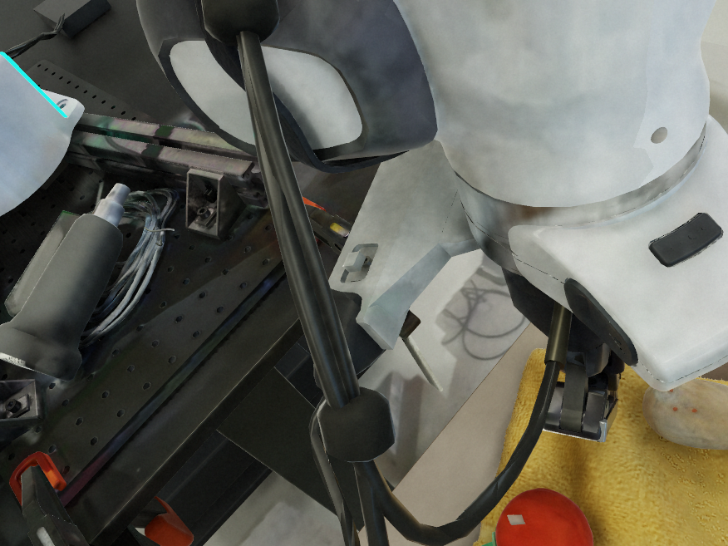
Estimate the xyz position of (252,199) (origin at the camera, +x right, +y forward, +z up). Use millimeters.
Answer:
(-92, 508, 60)

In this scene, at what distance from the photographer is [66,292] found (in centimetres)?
46.6

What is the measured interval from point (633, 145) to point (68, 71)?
33.01 inches

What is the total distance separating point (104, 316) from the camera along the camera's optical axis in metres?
0.497

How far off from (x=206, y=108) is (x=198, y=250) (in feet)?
1.044

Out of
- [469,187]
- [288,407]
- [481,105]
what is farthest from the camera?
[288,407]

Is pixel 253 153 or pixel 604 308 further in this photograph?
pixel 253 153

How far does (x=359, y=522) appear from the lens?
83.1cm

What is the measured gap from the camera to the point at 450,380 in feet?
4.055

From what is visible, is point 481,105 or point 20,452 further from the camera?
point 20,452

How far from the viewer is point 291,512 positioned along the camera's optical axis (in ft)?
3.913

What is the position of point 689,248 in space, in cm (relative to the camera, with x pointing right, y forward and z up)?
(9.8, 18.5, 0.8)

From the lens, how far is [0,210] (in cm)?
54.1

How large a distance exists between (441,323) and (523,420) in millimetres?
906

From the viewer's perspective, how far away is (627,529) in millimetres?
338

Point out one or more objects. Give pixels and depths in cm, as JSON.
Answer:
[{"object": "red tomato toy", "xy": [542, 543], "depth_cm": 31.8}, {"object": "toy potato", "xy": [686, 424], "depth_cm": 34.2}]

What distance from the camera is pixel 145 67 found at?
0.761m
